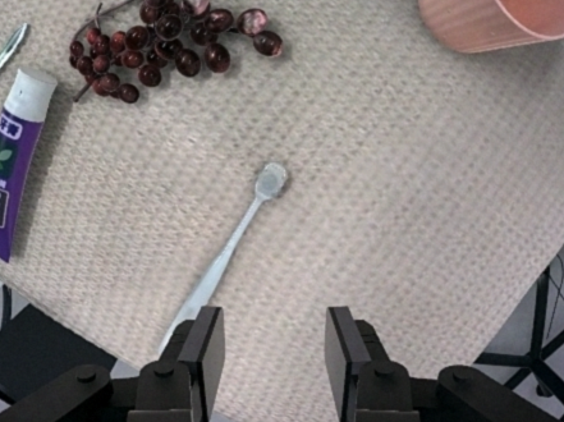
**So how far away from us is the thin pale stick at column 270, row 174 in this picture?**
About 26.3 centimetres.

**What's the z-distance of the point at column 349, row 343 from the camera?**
About 10.5 centimetres.

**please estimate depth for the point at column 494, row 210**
About 29.3 centimetres.

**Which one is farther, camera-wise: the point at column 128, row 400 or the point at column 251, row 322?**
The point at column 251, row 322.

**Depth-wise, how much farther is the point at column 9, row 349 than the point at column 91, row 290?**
About 7.2 centimetres.

